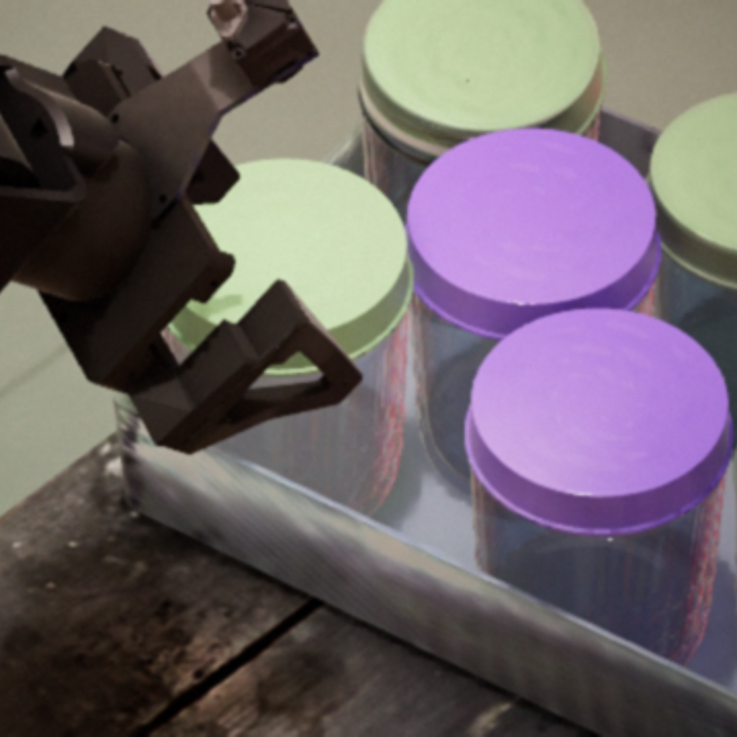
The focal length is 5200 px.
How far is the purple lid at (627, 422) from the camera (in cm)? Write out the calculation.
Actual size ≈ 9.6 cm
Opposite edges: (464, 422), (732, 422)
Size in the image = 732 - 464 = 268 px
Distance from the camera = focal length · actual size / size in the image = 5200 · 9.6 / 268 = 186.3 cm
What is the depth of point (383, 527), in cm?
191.7
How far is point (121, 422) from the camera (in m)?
1.97
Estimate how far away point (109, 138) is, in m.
1.72
